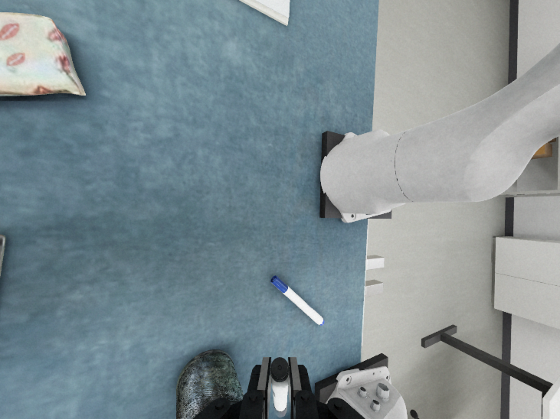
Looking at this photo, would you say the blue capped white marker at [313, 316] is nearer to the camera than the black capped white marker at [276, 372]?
No.

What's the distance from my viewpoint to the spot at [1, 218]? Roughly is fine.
22 centimeters.

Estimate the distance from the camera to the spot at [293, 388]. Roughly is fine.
13 centimeters.

